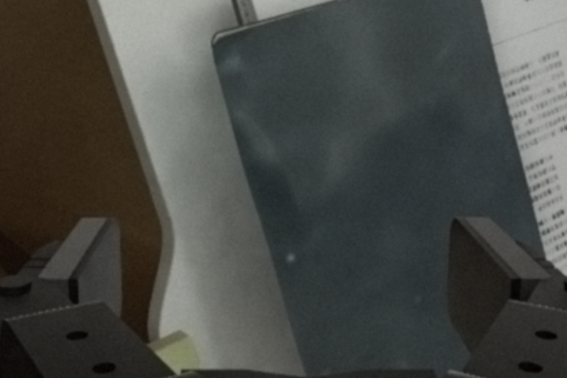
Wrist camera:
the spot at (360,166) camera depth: 13.6 in
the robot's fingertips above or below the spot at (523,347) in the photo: above
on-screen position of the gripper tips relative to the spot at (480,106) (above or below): below
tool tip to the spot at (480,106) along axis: 8.6 in
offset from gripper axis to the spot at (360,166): right by 1.6 in, down by 0.8 in
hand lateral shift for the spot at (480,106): right by 4.1 in
